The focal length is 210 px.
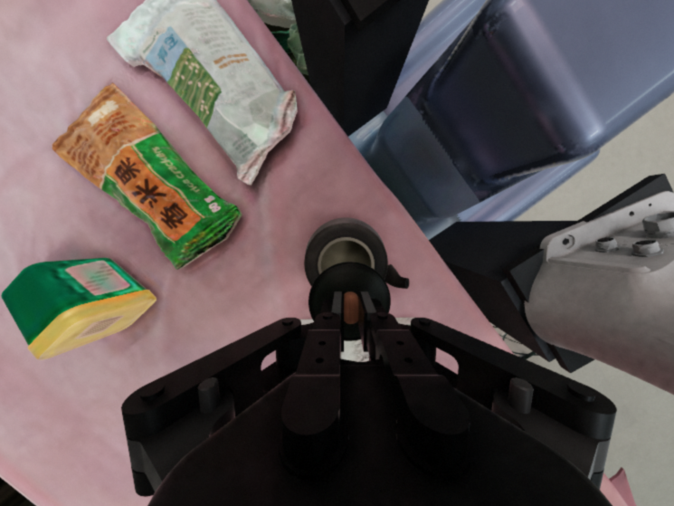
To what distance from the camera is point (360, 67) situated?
32.0cm

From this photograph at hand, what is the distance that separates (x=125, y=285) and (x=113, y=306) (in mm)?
36

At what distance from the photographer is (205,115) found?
0.235 m

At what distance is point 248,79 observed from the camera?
22.0 centimetres

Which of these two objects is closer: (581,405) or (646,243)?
(581,405)

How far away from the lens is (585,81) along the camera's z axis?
0.205 metres

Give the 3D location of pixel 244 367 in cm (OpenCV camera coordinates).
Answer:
(-3.1, 3.9, 7.3)

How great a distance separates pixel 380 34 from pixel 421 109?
0.458 ft

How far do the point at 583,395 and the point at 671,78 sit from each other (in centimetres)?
38.0

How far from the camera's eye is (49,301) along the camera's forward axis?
0.203 meters

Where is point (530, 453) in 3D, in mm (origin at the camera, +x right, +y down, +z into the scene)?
(40, 41, 42)

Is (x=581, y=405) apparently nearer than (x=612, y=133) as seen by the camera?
Yes

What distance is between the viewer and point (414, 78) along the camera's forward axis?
1.814ft

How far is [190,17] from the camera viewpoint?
0.212 meters

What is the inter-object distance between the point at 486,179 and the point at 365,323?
1.309ft

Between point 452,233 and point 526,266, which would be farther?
point 452,233

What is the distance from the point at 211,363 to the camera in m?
0.070
